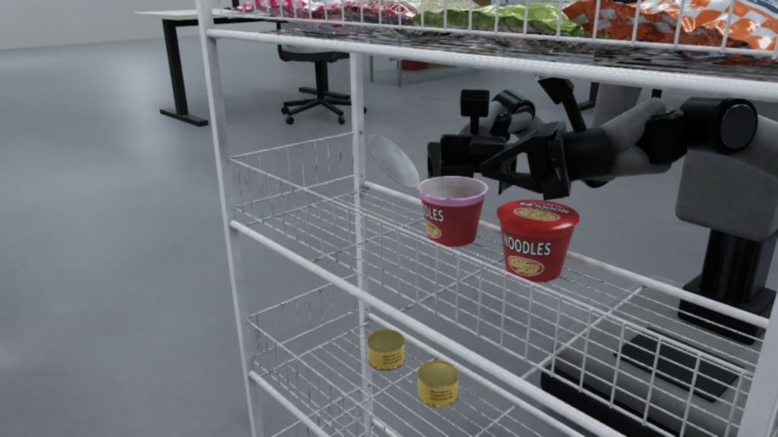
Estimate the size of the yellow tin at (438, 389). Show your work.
Physical size ≈ 7.4 cm
Opposite edges: (438, 360), (438, 407)
Apparent size = 407 − 360 = 47 px
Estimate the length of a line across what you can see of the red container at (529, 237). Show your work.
Physical size ≈ 8.0 cm
Opposite edges: (500, 227), (567, 250)
Apparent size = √((567 − 500)² + (250 − 227)²) = 71 px
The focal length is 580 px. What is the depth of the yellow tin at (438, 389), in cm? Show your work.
Distance = focal length × physical size / apparent size = 580 × 7.4 / 47 = 91.3 cm
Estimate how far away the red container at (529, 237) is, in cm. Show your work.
Distance = focal length × physical size / apparent size = 580 × 8.0 / 71 = 65.4 cm
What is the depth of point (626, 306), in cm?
138.1
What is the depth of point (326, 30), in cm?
70.2
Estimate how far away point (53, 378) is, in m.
1.473
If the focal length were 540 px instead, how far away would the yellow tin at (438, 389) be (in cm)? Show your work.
Distance = focal length × physical size / apparent size = 540 × 7.4 / 47 = 85.0 cm
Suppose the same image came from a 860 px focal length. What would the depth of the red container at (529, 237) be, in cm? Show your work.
Distance = focal length × physical size / apparent size = 860 × 8.0 / 71 = 96.9 cm
